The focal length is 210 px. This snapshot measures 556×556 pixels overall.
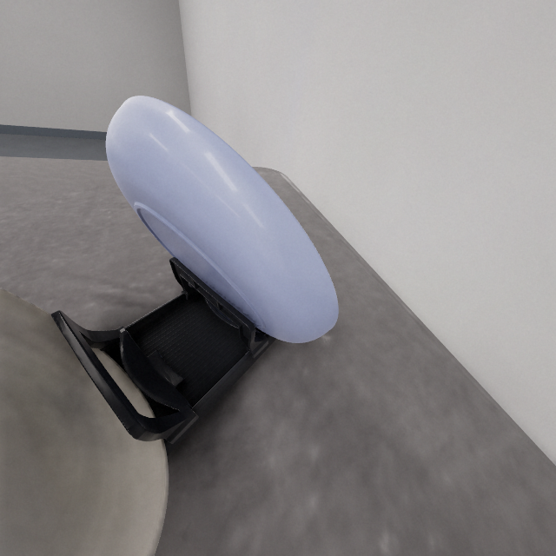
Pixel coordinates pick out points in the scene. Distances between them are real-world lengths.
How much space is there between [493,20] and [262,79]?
2.096 ft

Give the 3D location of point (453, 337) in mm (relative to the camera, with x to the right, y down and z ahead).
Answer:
(228, 77, 267)

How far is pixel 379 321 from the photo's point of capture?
0.270m

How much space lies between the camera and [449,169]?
0.241m

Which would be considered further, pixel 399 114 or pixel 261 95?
pixel 261 95

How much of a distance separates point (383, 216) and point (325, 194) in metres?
0.165

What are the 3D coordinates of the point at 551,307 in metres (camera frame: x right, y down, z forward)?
(0.251, 0.027, 0.189)

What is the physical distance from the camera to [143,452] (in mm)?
134

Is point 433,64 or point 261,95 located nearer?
point 433,64

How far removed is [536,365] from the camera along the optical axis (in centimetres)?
20.3

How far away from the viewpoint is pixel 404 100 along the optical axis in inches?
10.78

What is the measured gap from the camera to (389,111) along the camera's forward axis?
0.295 metres

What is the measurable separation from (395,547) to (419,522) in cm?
2.5

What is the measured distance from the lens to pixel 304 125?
48.4 centimetres

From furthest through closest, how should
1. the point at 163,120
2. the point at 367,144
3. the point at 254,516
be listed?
the point at 367,144 → the point at 254,516 → the point at 163,120

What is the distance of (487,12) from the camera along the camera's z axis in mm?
194

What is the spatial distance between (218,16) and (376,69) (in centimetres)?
117.5
